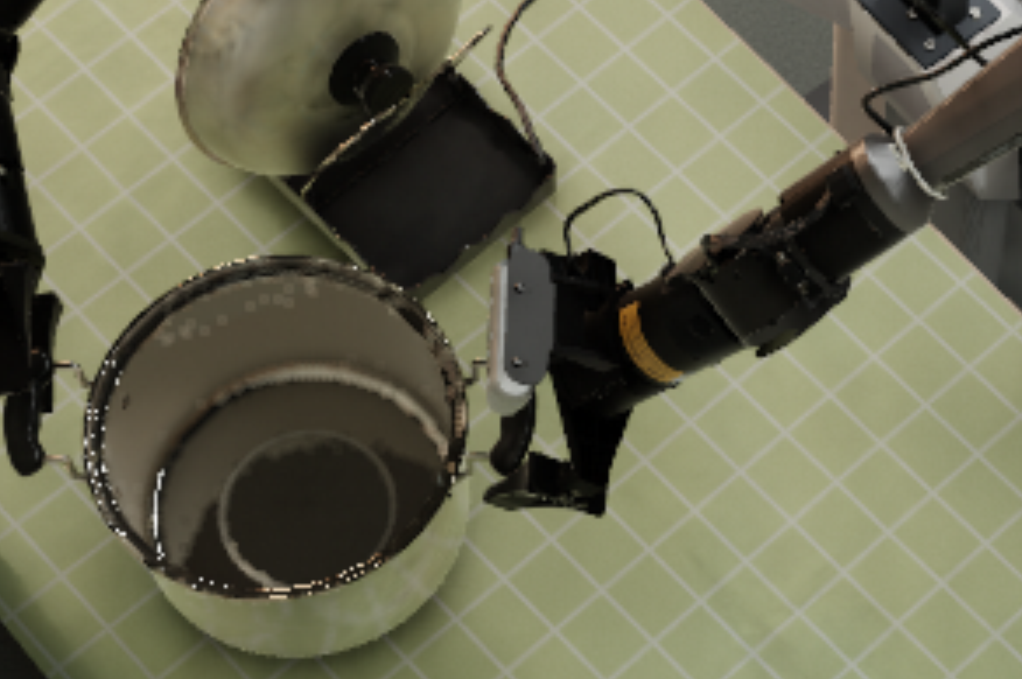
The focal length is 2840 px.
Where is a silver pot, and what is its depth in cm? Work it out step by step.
Position in the image: (257, 372)
Edges: (129, 323), (446, 573)
Apparent size = sqrt((446 - 129)^2 + (573 - 323)^2) = 404 px
Actual size ≈ 24.1 cm
Depth = focal length * actual size / apparent size = 2840 * 24.1 / 404 = 169.4 cm
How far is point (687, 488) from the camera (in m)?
1.795
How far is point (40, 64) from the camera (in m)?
1.917
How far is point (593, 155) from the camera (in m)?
1.894
